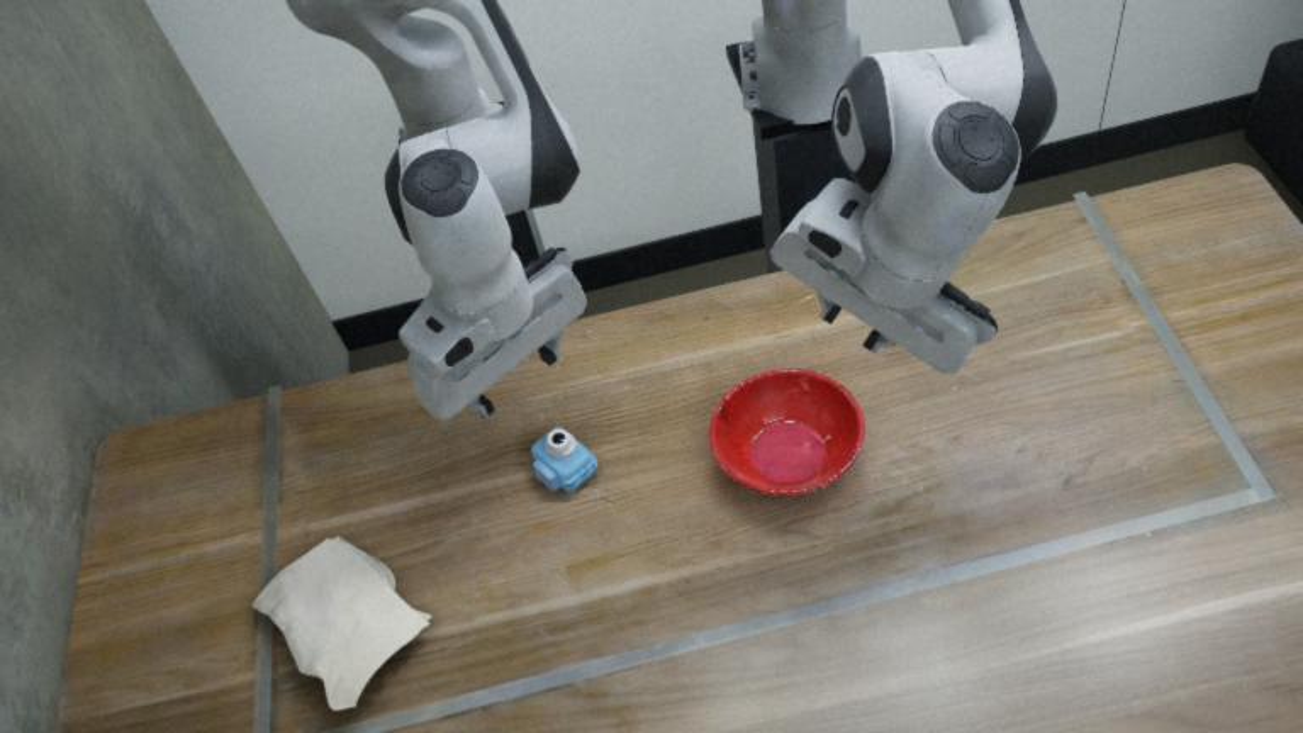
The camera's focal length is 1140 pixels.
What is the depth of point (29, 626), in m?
1.194
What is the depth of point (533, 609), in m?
1.186
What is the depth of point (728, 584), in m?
1.171
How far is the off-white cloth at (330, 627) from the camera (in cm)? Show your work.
Actual size ≈ 13.6 cm
Edge pixels: (295, 659), (391, 573)
Size in pixels = √((391 - 295)² + (659 - 573)²) = 129 px
Depth = focal length · actual size / size in pixels = 1140 · 13.6 / 129 = 120.2 cm
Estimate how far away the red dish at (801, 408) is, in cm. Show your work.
Actual size ≈ 16.6 cm
Edge pixels: (709, 431), (864, 431)
Size in pixels = 864 - 709 = 155 px
Depth = focal length · actual size / size in pixels = 1140 · 16.6 / 155 = 122.1 cm
